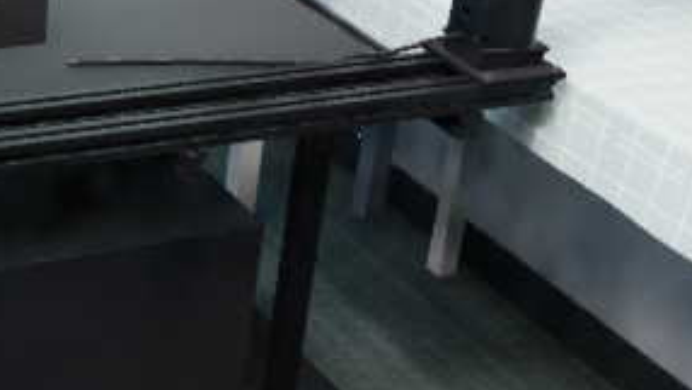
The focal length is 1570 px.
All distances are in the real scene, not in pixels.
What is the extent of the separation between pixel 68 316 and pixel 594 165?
0.604 meters

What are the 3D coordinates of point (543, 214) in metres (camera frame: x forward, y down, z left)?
(2.764, 0.034, -0.338)

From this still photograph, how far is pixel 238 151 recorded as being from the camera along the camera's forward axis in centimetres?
253.2

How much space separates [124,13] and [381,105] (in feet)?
1.212

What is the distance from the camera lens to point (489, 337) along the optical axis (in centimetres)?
273.1

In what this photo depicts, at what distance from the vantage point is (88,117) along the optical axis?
5.077 ft

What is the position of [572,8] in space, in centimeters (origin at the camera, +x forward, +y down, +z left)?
(199.8, -23.2, -28.0)

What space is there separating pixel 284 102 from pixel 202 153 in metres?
0.111

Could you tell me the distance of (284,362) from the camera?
1855 mm

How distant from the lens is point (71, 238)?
1744 millimetres

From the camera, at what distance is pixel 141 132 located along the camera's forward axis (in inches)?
58.88

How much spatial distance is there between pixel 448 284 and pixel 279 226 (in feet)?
1.132

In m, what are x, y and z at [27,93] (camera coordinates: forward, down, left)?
(1.591, -0.105, 0.326)

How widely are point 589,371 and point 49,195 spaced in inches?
46.17

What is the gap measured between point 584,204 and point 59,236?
1.172 m

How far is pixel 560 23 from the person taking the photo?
1943 millimetres

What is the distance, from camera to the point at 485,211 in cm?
289.8

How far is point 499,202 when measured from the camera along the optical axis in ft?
9.381
